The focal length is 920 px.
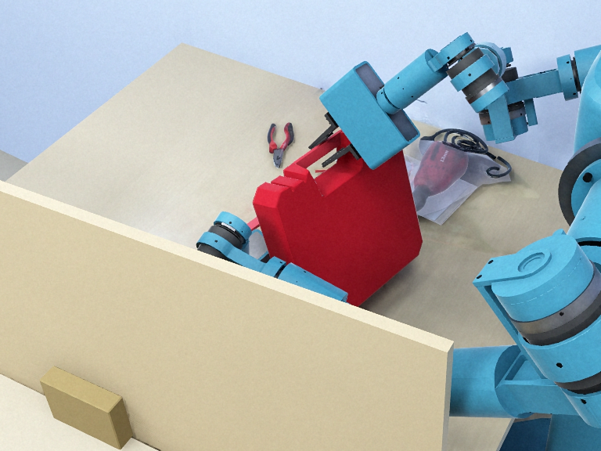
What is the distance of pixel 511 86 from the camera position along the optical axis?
152.6cm

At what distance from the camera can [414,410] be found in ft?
3.42

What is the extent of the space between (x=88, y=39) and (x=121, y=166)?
0.81 metres

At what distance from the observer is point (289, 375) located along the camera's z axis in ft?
3.70

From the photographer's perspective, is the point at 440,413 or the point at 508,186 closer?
the point at 440,413

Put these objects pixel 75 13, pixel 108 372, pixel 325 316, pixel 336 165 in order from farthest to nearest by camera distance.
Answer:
pixel 75 13
pixel 336 165
pixel 108 372
pixel 325 316

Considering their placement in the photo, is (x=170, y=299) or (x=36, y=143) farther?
(x=36, y=143)

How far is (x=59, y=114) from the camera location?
301.2 cm

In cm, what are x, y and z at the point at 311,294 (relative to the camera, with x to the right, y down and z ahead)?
(1.2, 7.8, 103.0)

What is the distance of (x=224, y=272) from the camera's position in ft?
3.50

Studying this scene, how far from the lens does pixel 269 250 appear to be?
1.44 m

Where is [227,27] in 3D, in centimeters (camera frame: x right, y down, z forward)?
(-18.2, -49.2, 227.9)

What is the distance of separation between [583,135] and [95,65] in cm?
193.2

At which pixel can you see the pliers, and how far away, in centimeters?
(278, 160), 198.0 centimeters

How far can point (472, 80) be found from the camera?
4.119 feet

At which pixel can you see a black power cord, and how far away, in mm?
[450, 131], 1952 mm

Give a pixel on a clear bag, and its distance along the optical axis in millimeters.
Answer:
(444,214), 1818 millimeters

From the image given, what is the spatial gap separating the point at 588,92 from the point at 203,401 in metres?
0.65

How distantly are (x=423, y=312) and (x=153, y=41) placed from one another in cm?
124.9

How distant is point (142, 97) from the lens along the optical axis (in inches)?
87.58
